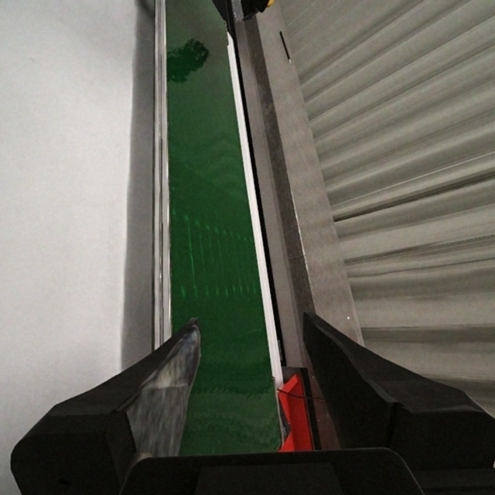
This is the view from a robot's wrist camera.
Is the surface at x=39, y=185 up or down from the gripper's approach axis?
up
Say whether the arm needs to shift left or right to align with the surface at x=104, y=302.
left
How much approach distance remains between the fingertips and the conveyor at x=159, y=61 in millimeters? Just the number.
186
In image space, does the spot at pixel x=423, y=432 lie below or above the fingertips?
below
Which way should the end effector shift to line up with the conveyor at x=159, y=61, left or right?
left
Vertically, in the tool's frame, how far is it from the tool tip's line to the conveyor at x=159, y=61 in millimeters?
up by 233
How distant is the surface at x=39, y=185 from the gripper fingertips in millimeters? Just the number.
205
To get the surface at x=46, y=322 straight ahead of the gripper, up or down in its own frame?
down
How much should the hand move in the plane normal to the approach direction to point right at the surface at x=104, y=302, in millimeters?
left by 133 and down by 18
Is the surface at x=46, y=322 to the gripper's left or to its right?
left
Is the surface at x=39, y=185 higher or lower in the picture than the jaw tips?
higher
